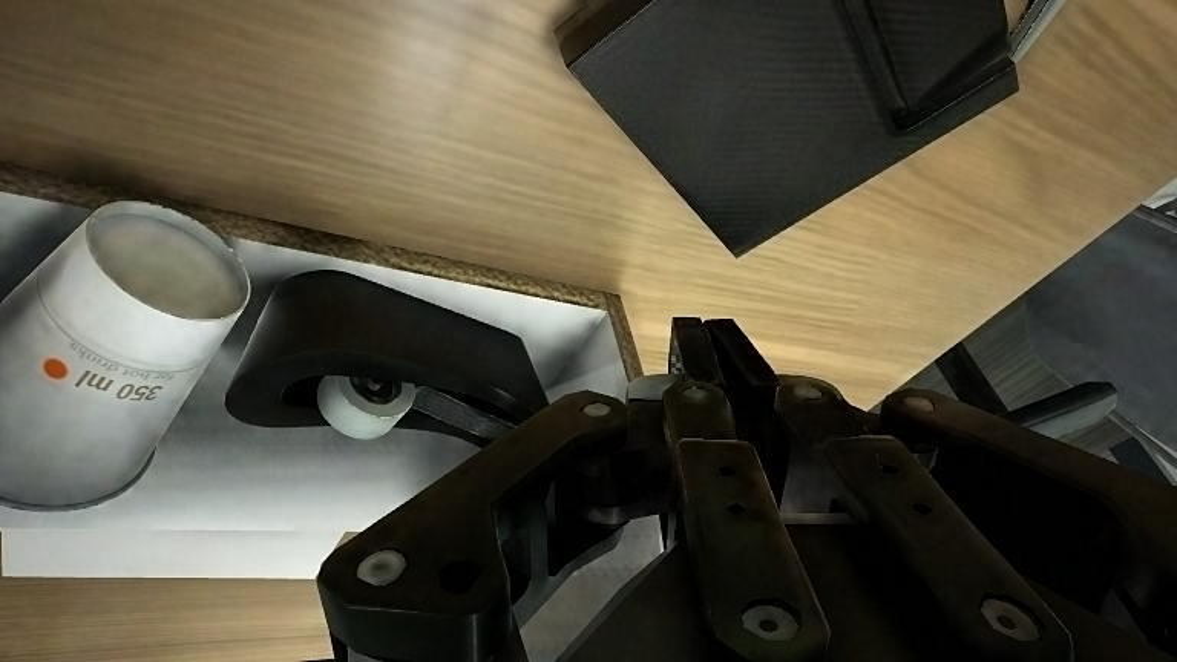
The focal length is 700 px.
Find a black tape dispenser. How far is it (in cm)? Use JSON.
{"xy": [365, 334], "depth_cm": 30.7}
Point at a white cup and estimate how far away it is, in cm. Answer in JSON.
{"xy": [75, 431], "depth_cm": 26.4}
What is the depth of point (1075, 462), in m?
0.108
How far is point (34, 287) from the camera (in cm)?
25.0
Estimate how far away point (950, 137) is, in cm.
36.4
